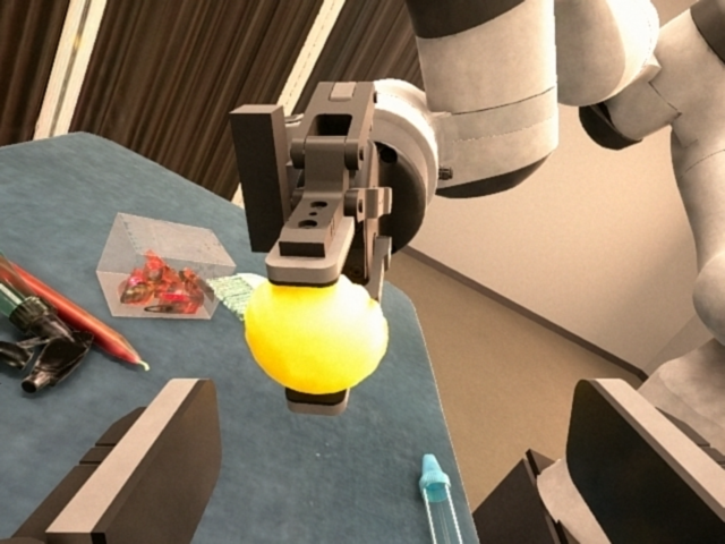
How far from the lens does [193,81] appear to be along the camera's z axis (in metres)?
1.013

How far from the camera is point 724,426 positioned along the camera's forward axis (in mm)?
470

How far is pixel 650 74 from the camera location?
0.545m

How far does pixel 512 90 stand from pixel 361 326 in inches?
9.42

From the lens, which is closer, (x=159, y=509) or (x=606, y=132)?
(x=159, y=509)

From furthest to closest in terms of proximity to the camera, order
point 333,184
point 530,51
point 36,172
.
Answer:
point 36,172 > point 530,51 > point 333,184

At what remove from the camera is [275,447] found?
1.397 feet

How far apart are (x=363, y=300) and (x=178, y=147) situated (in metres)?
1.102

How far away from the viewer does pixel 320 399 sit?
0.159m

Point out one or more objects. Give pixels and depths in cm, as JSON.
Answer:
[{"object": "translucent box", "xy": [182, 263], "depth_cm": 47.0}]

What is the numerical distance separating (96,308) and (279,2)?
932 mm

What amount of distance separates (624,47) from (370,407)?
18.51 inches

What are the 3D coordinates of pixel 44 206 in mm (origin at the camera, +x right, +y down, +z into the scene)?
(-392, -80, 559)

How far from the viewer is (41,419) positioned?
33.3 centimetres

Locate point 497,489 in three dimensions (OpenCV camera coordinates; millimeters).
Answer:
(197, 316, 662)

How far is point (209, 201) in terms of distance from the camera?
0.842 metres

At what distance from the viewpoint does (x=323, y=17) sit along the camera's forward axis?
1235mm

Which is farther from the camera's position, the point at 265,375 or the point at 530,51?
the point at 265,375
